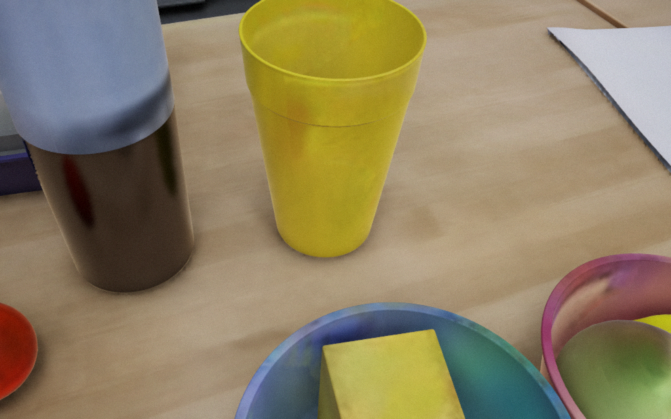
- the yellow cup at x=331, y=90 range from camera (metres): 0.249
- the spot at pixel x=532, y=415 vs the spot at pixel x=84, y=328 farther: spot at pixel x=84, y=328
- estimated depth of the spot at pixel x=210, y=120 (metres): 0.433
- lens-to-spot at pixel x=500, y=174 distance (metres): 0.406
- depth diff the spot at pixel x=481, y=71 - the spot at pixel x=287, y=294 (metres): 0.171
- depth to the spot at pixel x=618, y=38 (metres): 0.539
